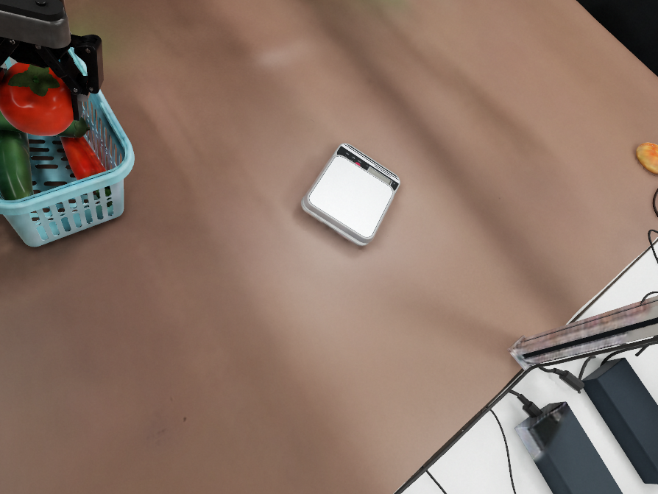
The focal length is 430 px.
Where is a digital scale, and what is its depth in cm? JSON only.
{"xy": [352, 205], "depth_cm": 79.9}
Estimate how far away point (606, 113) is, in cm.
122.8
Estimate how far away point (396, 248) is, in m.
0.83
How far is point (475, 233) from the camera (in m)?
0.90
